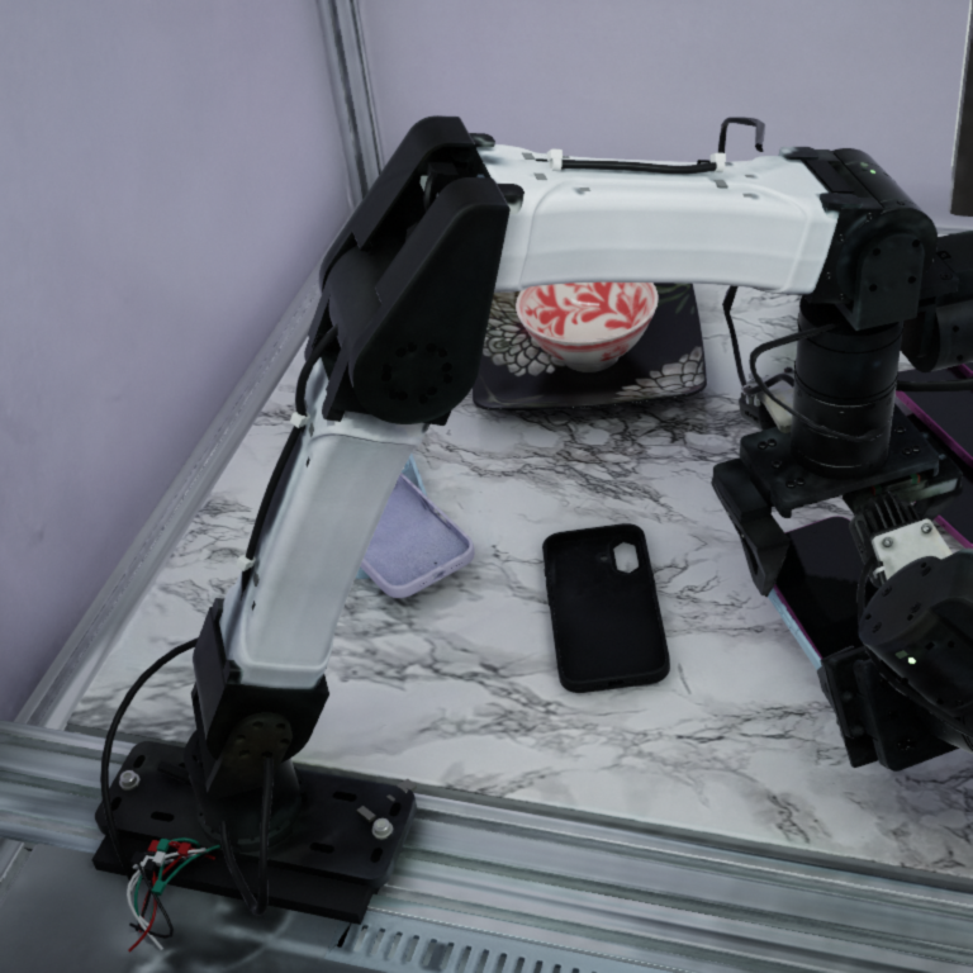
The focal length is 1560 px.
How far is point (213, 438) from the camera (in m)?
1.329
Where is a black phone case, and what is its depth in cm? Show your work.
Position in the image: (589, 651)
Edges: (551, 615), (658, 600)
Size in pixels = √((658 − 551)² + (615 − 600)²) = 108 px
True size ≈ 7.6 cm
Distance = focal length × true size ÷ size in pixels = 1560 × 7.6 ÷ 108 = 109.8 cm
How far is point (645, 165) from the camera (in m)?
0.763
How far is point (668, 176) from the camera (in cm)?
76.7
